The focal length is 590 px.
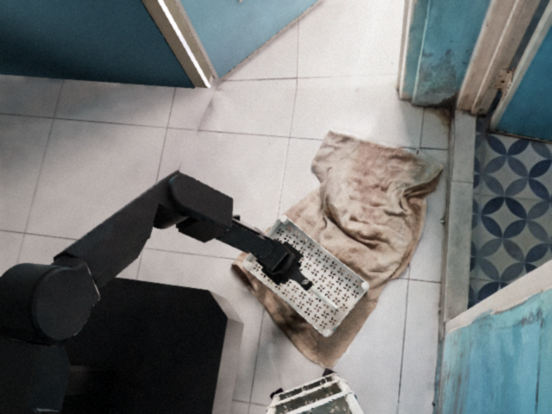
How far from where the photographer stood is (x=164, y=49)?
1.69 meters

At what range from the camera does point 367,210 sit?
1718 mm

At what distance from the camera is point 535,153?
1.71 meters

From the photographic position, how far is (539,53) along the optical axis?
1300mm

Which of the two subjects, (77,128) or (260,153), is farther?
(77,128)

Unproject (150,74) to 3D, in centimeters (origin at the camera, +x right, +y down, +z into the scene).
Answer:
(-39.8, -42.0, 187.1)

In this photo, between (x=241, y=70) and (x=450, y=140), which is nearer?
(x=450, y=140)

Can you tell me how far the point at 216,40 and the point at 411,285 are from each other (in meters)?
0.90

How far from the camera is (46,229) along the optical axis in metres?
1.87

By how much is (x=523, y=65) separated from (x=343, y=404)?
2.840 ft

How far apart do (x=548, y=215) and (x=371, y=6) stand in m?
0.85

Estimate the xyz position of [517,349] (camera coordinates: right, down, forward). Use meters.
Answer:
(0.314, 0.186, 0.770)

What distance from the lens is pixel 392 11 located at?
74.65 inches

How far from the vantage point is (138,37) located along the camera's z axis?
164.7cm

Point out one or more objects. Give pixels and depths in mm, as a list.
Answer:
- white perforated shelf (284, 223): 1710 mm

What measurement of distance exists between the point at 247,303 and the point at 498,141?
87.5 cm

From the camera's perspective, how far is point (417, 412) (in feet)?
5.17

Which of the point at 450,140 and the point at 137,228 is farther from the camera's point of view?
the point at 450,140
